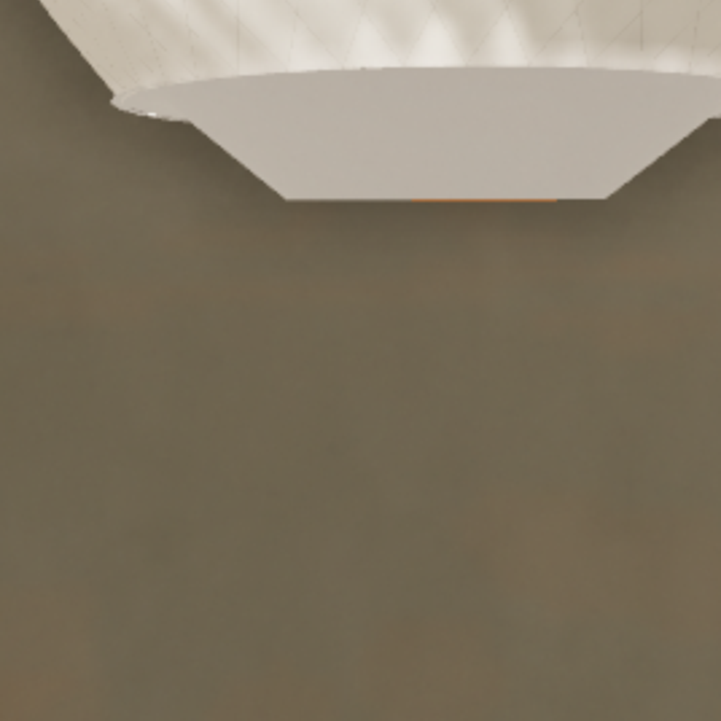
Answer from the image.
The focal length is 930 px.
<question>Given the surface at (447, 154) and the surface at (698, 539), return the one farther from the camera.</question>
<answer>The surface at (698, 539).</answer>
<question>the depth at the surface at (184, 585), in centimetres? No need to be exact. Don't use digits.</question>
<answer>Eight centimetres.</answer>
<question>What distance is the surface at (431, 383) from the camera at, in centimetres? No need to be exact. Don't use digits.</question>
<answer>Eight centimetres.</answer>
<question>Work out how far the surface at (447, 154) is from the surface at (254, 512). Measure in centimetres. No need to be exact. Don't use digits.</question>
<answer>Five centimetres.</answer>
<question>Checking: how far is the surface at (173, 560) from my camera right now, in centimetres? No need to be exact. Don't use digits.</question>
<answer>Eight centimetres.</answer>
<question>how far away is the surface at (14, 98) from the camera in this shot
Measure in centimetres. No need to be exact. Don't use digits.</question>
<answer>Seven centimetres.</answer>
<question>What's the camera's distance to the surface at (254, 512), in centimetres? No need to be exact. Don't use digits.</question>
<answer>Eight centimetres.</answer>
